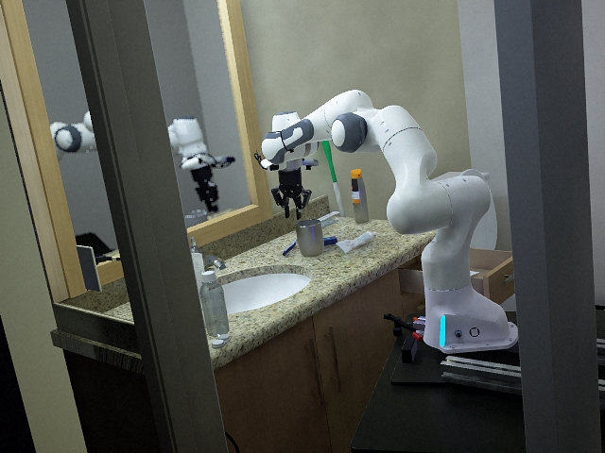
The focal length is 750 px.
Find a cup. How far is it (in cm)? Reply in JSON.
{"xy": [314, 248], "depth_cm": 239.8}
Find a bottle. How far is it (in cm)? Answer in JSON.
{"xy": [358, 203], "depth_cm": 270.8}
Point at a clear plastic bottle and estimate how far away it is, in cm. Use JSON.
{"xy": [221, 321], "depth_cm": 186.2}
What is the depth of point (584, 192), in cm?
96.6
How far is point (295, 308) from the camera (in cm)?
199.2
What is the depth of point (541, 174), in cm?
86.7
